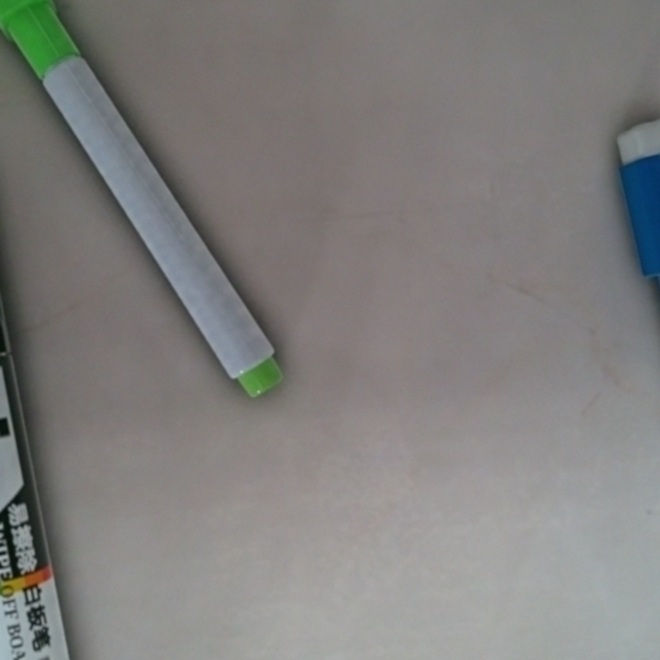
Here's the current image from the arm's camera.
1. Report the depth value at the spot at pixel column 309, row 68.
183 mm
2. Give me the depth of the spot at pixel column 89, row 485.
174 mm
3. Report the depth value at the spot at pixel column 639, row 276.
191 mm
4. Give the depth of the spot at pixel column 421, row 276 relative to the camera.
185 mm
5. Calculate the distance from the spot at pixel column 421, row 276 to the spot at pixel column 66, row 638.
104 mm
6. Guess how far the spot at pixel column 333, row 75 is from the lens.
183 mm
